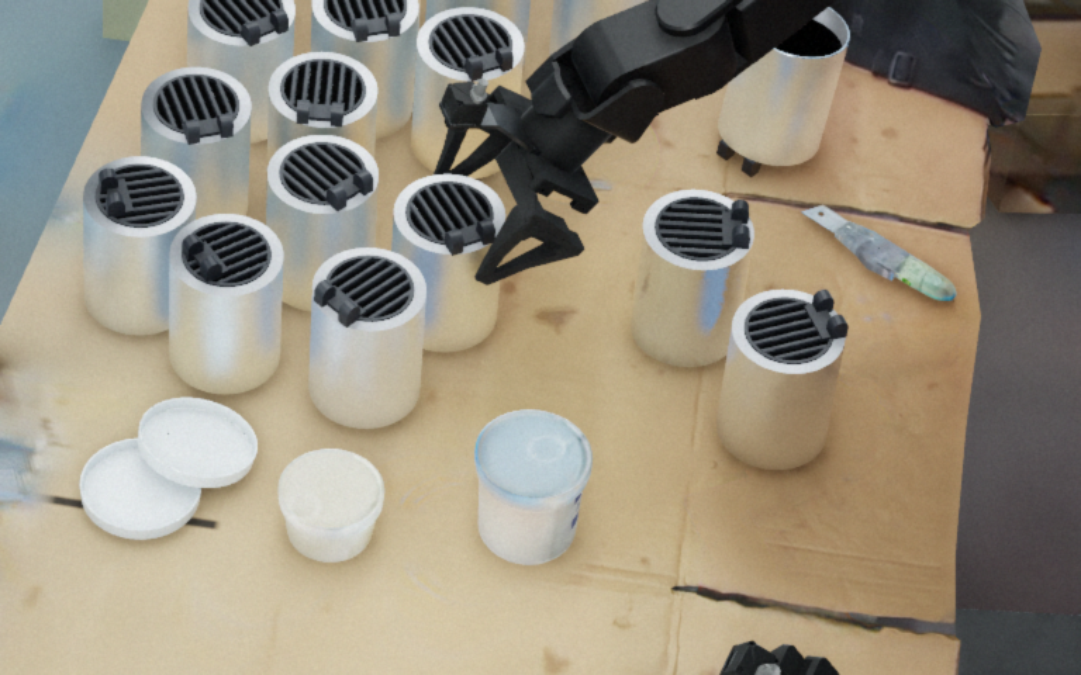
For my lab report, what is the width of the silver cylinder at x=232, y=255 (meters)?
0.08
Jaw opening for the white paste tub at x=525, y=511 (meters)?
0.08
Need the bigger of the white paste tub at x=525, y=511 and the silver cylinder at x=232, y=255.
silver cylinder
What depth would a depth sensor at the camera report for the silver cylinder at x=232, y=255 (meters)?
2.88
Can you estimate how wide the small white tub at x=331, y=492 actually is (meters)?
0.07
